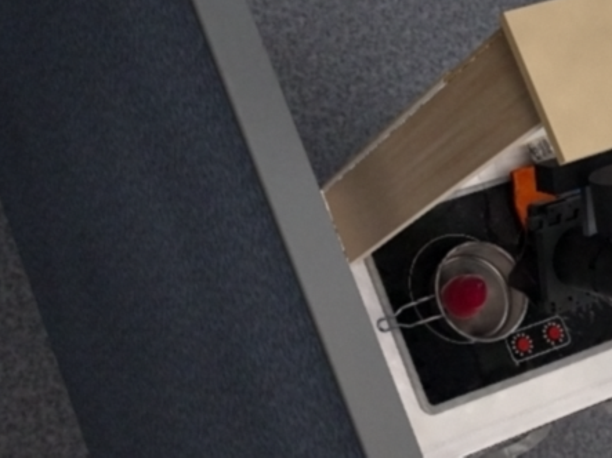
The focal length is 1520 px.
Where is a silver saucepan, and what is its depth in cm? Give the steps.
Pixel: (495, 261)
Edges: (431, 278), (492, 342)
Span in pixels = √((492 - 431)² + (342 - 278)²) = 88 px
Physical span ≈ 8.3 cm
Distance = focal length · physical span / span in pixels = 1520 · 8.3 / 88 = 143.4 cm
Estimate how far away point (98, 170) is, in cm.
153.9
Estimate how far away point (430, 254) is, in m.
1.456
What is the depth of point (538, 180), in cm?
131.3
